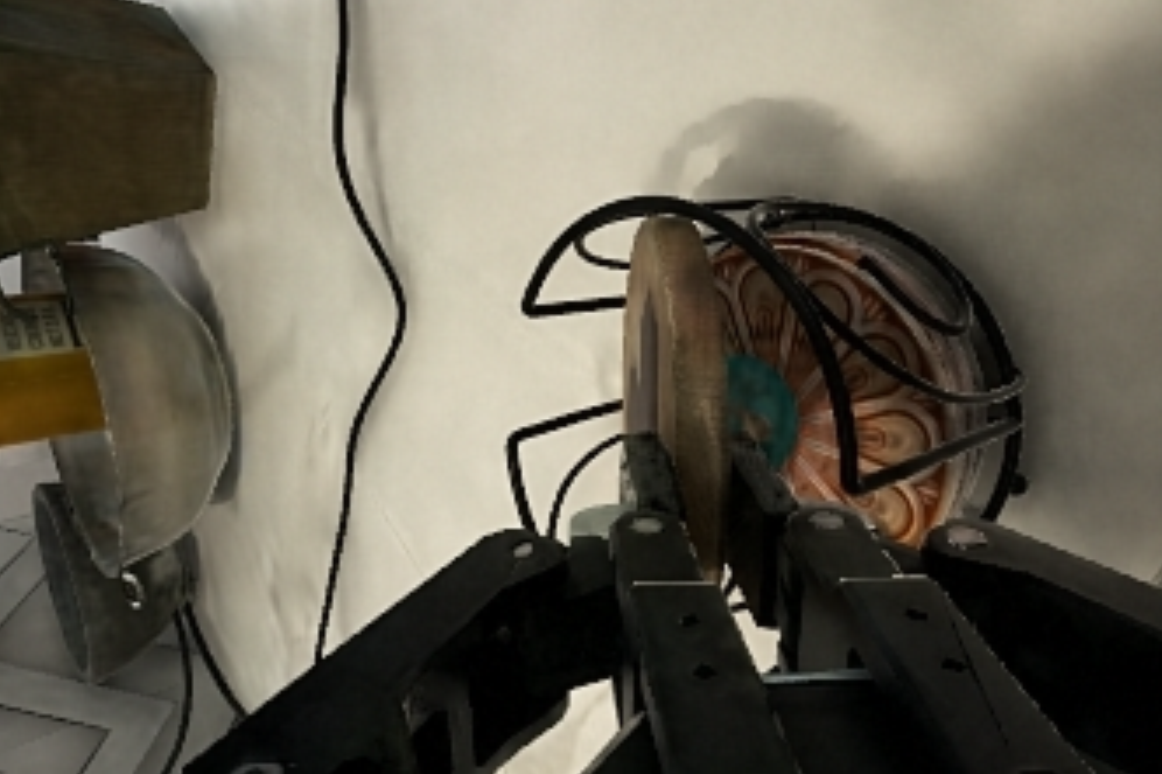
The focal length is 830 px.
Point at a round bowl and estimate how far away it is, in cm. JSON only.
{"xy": [141, 394], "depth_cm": 57.8}
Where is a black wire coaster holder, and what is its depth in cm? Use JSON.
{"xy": [855, 485], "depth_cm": 15.5}
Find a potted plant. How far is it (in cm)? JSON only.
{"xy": [12, 64], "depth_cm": 47.5}
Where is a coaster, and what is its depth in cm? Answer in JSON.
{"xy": [677, 390], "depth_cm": 14.8}
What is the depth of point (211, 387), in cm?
64.1
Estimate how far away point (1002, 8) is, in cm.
19.6
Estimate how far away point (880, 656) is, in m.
0.090
